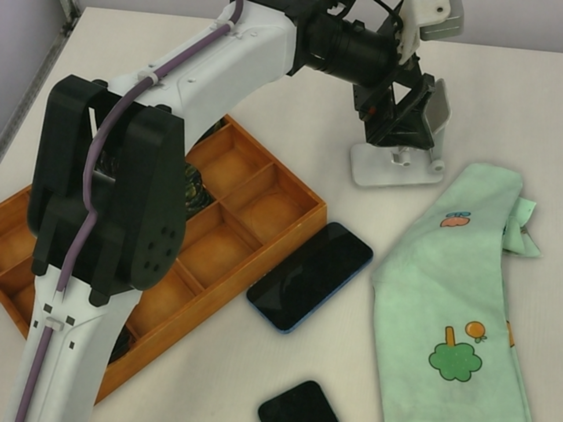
### how far between the green cloth near (x=446, y=310) and the spot at pixel (x=501, y=282)
Reply in plain English.
Roughly 6.7 cm.

### Identify the one closer to the camera: the spot at pixel (x=347, y=51) or the spot at pixel (x=177, y=176). Reply in plain English.
The spot at pixel (x=177, y=176) sits closer.

### Need depth of the spot at pixel (x=77, y=275) from the camera. Reply in plain English.
The depth is 45.9 cm.

### Check whether the spot at pixel (x=413, y=31) lies at a greater depth than the green cloth near (x=446, y=310).
no

### Need depth of the spot at pixel (x=101, y=398) from the camera. Reply in plain English.
Estimated at 69.7 cm.

